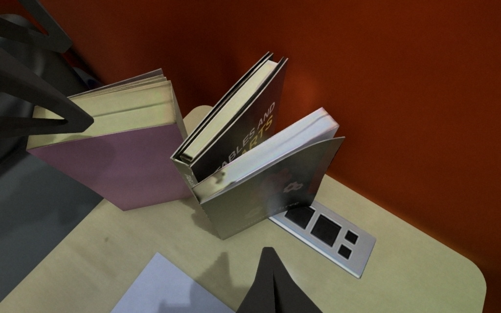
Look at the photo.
<question>How much should the claw move across and up or down to aim at the black book @ (307, 148)?
a. 40 millimeters right, 27 millimeters up
b. 40 millimeters left, 27 millimeters up
c. 40 millimeters right, 27 millimeters down
d. 40 millimeters left, 27 millimeters down</question>
<answer>a.</answer>
<question>Are the gripper fingertips closer than 180 millimeters to the silver socket strip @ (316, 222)?
a. No
b. Yes</question>
<answer>a.</answer>
<question>distance left right from fingers to the spot at (40, 7)?
a. 168 millimeters left
b. 168 millimeters right</question>
<answer>a.</answer>
<question>how much do we translate the arm in the plane at right angles to the fingers to target the spot at (196, 292)
a. 84 millimeters left, 197 millimeters down
b. 84 millimeters right, 197 millimeters up
c. 84 millimeters right, 197 millimeters down
d. 84 millimeters left, 197 millimeters up</question>
<answer>a.</answer>
<question>Quick one: in the hand's frame, is the spot at (40, 7) up or down from the tool line, and how far?
a. 136 millimeters up
b. 136 millimeters down</question>
<answer>a.</answer>
